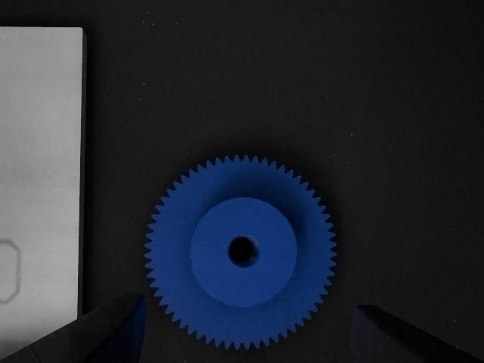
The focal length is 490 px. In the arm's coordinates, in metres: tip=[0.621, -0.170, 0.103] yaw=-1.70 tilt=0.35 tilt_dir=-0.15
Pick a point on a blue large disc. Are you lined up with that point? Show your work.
Blue large disc: pixel (205, 203)
Going straight down, the gripper lands at: (239, 301)
Error right in the image ≈ -0.013 m
Error up in the image ≈ 0.030 m
Image right, in the arm's axes = (cos(yaw), sin(yaw)) = (cos(-1.70), sin(-1.70)) = (-0.129, -0.992)
Image up, in the arm's axes = (-sin(yaw), cos(yaw)) = (0.992, -0.129)
Move = error right × image right + error up × image up = -0.013 × (-0.129, -0.992) + 0.030 × (0.992, -0.129) = (0.031, 0.009) m
Target = tip + move = (0.621, -0.170) + (0.031, 0.009) = (0.652, -0.161) m
Length of the move = √(0.031² + 0.009²) = 0.032 m
Lined up (within 0.02 m)? 0.032 ≥ 0.02, so no
